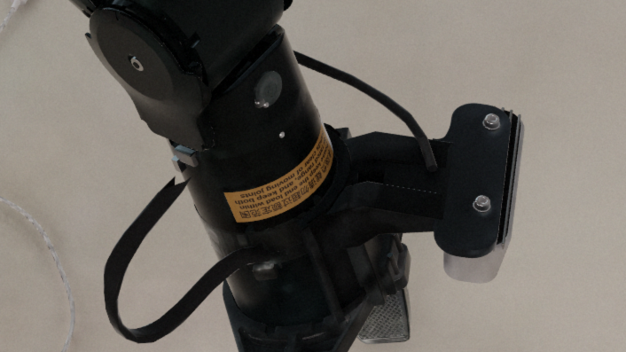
Operator: camera to the spot at (69,19) distance pls
Measure in m. Leave out the unit.
Robot: 1.81
Operator: What distance separates the spot at (335,249) from the camera, in m? Leave out the unit.
Robot: 1.48
Operator: how far away is the spot at (328,9) from the camera in this shot
Measure in m. Leave out the unit.
Robot: 1.81
Operator: What's the camera's distance to the spot at (214,328), in m? Leave out the unit.
Robot: 1.66
Operator: So how far is the spot at (328,9) from the spot at (142,322), in m? Leave out the unit.
Robot: 0.22
